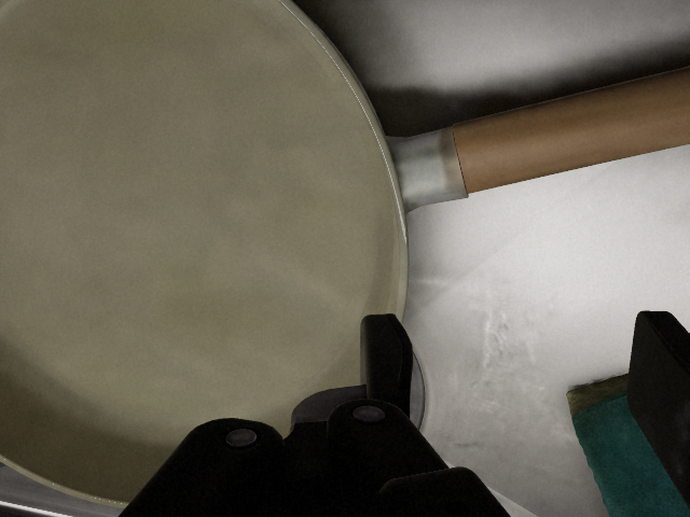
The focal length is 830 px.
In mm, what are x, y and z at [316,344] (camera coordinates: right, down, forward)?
(-15, 44, 428)

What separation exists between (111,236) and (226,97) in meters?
0.101

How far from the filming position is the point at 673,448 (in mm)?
146

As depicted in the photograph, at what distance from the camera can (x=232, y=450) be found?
113mm

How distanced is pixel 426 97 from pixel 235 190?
0.104m

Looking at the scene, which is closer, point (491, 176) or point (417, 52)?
point (491, 176)

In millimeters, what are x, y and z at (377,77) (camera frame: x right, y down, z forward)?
(15, -83, 380)

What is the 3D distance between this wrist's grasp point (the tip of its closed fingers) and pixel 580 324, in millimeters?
234

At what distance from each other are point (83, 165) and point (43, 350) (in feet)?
0.379

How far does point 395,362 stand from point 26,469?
0.354 meters

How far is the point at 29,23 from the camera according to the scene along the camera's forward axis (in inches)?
15.97

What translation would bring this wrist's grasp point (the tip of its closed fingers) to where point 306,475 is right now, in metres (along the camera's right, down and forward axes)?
(-0.039, 0.012, -0.054)

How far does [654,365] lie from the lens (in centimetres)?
15.4

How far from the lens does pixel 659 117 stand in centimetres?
31.6

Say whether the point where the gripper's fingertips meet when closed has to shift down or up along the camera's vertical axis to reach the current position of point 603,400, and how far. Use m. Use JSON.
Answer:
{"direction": "down", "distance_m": 0.046}

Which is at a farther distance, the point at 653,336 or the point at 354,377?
the point at 354,377

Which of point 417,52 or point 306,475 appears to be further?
point 417,52

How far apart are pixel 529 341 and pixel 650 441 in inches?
9.72

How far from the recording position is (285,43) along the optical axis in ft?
1.247

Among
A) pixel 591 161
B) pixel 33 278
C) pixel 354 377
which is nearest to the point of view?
pixel 591 161

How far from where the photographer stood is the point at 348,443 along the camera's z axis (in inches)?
4.52

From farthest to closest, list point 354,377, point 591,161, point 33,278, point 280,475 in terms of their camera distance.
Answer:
point 33,278
point 354,377
point 591,161
point 280,475

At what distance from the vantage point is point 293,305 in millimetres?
424

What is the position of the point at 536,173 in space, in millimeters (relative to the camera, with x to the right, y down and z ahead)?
(77, -34, 333)

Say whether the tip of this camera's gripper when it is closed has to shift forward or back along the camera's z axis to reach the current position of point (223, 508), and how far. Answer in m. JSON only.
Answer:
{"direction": "back", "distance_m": 0.068}

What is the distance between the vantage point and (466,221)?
39.2 centimetres

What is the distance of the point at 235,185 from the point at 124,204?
6.2cm
